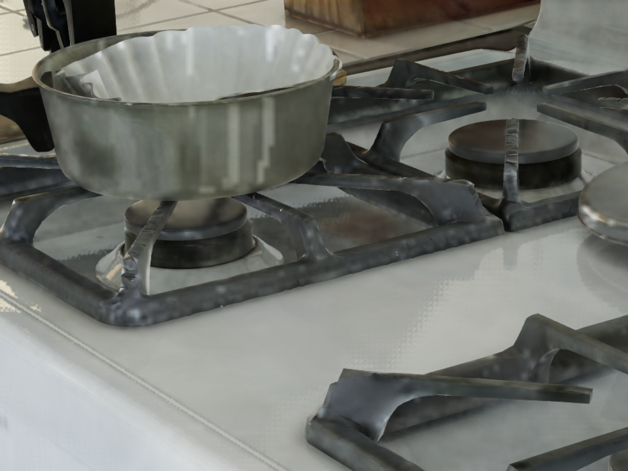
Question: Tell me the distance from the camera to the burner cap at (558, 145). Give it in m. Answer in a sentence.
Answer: From the lens, the burner cap at (558, 145) is about 1.252 metres away.

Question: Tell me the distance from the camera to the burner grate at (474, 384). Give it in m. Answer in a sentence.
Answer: From the lens, the burner grate at (474, 384) is about 0.850 metres away.

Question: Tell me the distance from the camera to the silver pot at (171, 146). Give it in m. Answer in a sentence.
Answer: From the lens, the silver pot at (171, 146) is about 1.063 metres away.

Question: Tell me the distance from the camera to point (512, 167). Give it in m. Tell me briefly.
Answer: From the lens, point (512, 167) is about 1.126 metres away.

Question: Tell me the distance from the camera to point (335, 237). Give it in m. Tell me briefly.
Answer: From the lens, point (335, 237) is about 1.204 metres away.

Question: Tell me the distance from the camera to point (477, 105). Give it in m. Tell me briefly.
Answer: From the lens, point (477, 105) is about 1.247 metres away.

